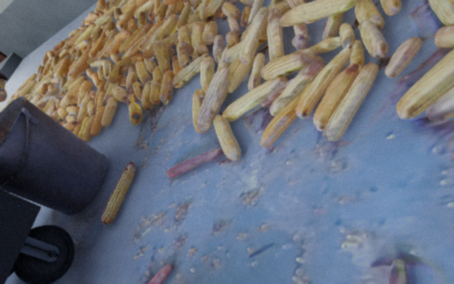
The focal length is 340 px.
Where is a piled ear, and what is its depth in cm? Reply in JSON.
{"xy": [204, 118], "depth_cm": 97.3}
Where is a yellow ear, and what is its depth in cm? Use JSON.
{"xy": [163, 47], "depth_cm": 138.8}
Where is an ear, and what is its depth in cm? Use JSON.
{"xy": [227, 143], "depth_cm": 86.8}
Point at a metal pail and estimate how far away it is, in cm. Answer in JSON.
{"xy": [33, 175], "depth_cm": 107.6}
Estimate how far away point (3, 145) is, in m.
0.998
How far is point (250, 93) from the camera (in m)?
0.929
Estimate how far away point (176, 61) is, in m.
1.353
